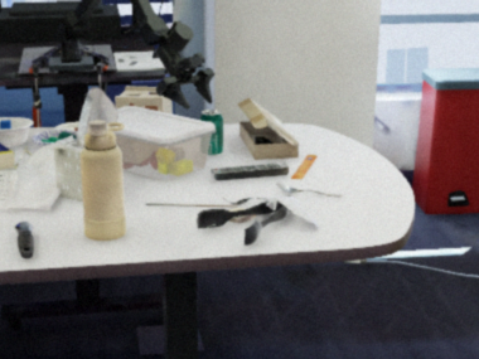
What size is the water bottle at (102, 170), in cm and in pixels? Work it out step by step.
Actual size ≈ 26.2 cm
Endpoints: (102, 121), (104, 240)
Size in pixels = √((104 - 102)² + (240 - 121)²) = 119 px
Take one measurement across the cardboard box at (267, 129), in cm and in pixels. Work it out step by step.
Actual size ≈ 12.4 cm
Endpoints: (245, 144), (280, 121)
Size in pixels = √((280 - 245)² + (144 - 121)²) = 42 px
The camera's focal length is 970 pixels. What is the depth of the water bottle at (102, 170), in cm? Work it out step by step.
Depth = focal length · actual size / size in pixels = 970 · 26.2 / 119 = 213.6 cm
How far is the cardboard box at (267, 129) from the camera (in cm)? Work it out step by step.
Depth = focal length · actual size / size in pixels = 970 · 12.4 / 42 = 286.4 cm
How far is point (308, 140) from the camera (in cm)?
289.2
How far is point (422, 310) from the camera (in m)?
3.538
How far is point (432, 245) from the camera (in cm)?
414.1
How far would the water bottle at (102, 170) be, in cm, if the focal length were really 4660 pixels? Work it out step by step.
Depth = focal length · actual size / size in pixels = 4660 · 26.2 / 119 = 1026.0 cm
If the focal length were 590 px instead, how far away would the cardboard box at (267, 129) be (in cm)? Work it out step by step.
Depth = focal length · actual size / size in pixels = 590 · 12.4 / 42 = 174.2 cm
